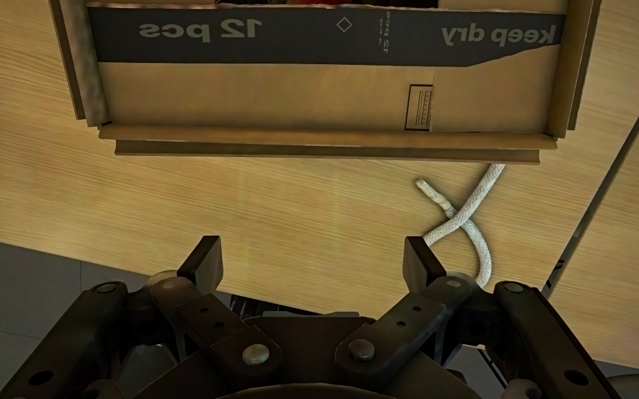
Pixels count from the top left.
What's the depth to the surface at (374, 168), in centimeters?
56.0 centimeters
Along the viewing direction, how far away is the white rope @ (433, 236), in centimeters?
58.1 centimeters
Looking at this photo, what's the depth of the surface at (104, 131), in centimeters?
27.3 centimeters
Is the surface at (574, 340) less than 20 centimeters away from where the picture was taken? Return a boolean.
True
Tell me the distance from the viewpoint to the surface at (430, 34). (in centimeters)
26.5 centimeters
